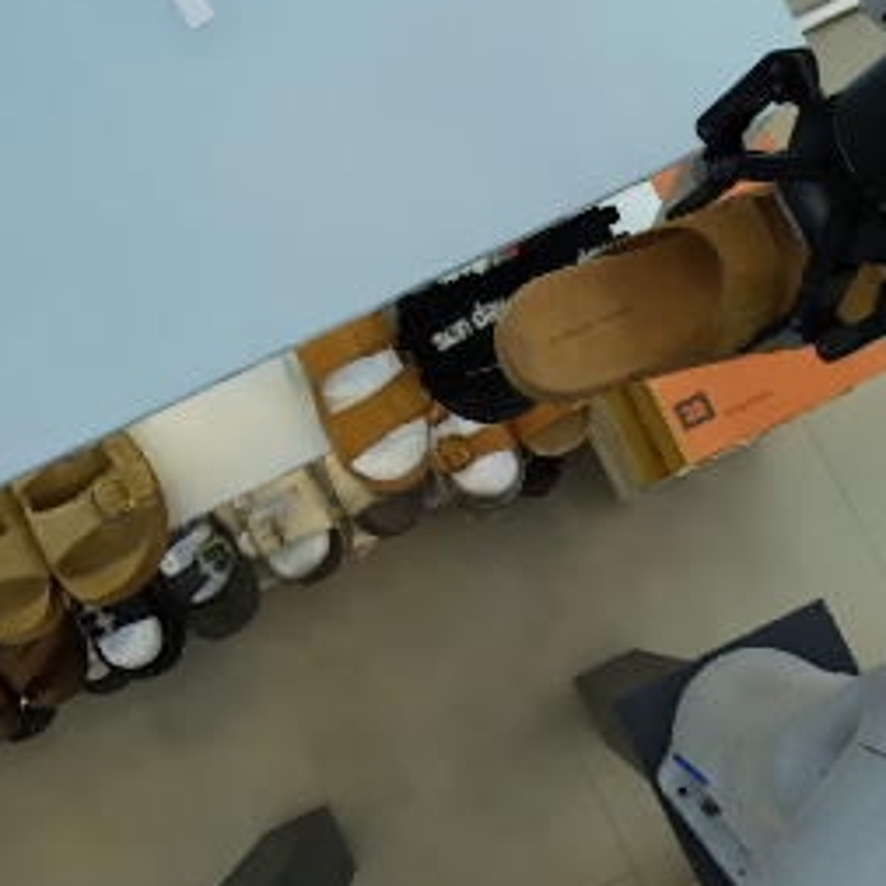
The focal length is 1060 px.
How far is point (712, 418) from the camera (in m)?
1.274
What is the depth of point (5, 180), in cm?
61.7
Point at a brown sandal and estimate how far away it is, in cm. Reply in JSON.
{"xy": [320, 362], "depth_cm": 86.5}
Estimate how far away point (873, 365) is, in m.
1.279
